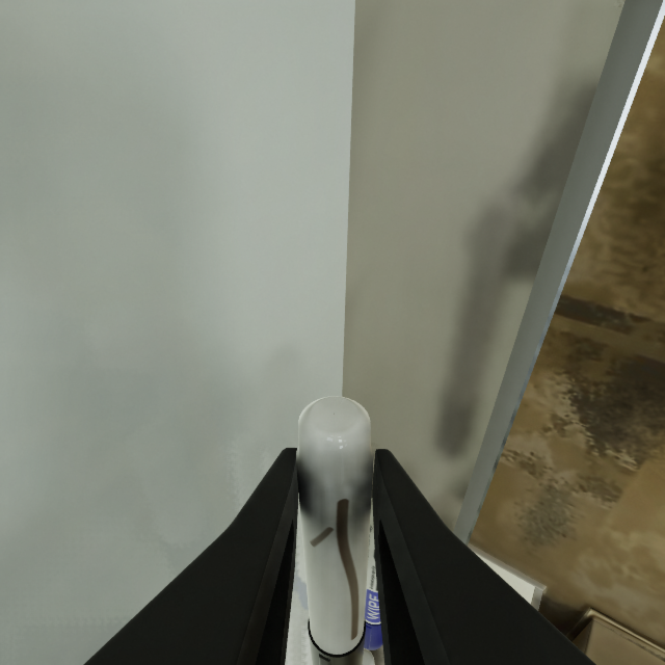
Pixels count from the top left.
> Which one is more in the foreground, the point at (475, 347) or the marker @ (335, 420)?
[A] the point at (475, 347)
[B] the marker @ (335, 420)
[B] the marker @ (335, 420)
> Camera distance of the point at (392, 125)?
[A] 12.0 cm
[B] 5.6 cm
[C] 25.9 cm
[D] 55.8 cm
[A] 12.0 cm
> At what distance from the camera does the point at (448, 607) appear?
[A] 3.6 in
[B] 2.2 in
[B] 2.2 in
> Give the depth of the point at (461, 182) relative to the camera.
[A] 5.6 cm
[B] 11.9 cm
[B] 11.9 cm
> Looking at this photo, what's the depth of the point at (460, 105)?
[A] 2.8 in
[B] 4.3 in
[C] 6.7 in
[B] 4.3 in
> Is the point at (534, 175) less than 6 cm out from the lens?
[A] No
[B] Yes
[A] No
